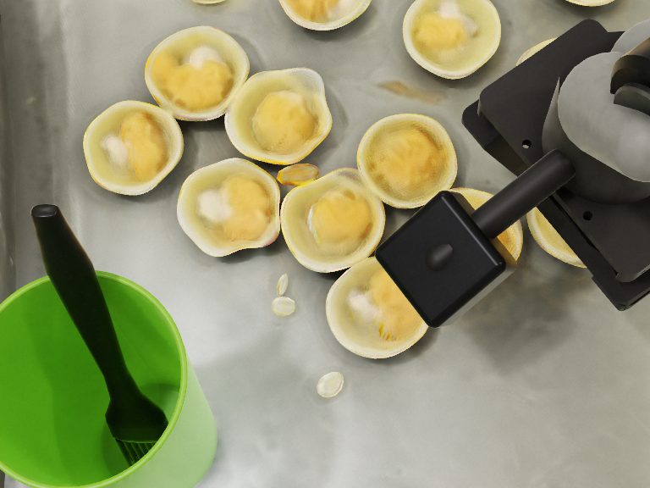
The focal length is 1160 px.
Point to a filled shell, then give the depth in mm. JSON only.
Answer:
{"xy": [234, 212], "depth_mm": 598}

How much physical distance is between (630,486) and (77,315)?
287mm

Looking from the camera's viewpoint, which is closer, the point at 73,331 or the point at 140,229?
the point at 73,331

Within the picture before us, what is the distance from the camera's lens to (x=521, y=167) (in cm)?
58.1

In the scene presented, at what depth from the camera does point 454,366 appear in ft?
1.923

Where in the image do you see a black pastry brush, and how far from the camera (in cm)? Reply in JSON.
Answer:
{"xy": [81, 302], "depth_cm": 43.1}

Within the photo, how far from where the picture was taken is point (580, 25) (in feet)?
1.663

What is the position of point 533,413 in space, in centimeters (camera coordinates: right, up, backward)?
(10.4, -8.4, -57.7)

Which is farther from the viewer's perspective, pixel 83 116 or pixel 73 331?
pixel 83 116

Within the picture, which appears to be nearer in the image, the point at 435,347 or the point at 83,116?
the point at 435,347

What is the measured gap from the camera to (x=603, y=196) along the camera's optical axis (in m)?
0.474

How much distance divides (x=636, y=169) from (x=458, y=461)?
237 millimetres

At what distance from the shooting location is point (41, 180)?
24.67 inches

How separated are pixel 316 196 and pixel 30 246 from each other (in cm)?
15.4

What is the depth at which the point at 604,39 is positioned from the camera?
45.5cm

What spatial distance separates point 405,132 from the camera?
0.607 meters

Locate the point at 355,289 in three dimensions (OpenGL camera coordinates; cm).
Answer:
(1.5, -2.3, -59.0)

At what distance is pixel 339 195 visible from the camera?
597 mm

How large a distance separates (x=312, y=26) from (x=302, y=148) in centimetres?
6.9
